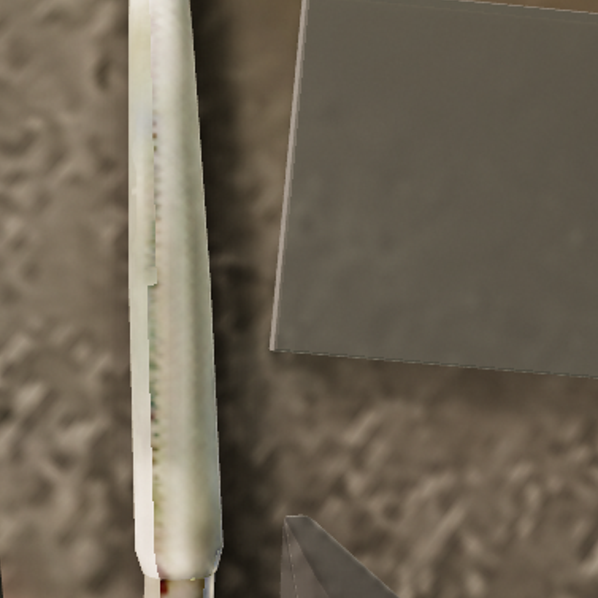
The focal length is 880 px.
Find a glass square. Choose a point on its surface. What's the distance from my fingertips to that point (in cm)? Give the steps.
Where the fingertips would meet: at (142, 574), depth ≈ 10.7 cm
Glass square: at (554, 154), depth ≈ 14.5 cm
Forward = object depth - fingertip depth = 14.5 - 10.7 = 3.8 cm
Right of the fingertips ≈ 6.7 cm
Down from the fingertips ≈ -5.3 cm
Distance = √(forward² + right² + down²) = √(3.8² + 6.7² + (-5.3)²) = 9.3 cm
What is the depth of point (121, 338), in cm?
14.3
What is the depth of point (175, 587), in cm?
12.7
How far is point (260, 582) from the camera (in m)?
0.139
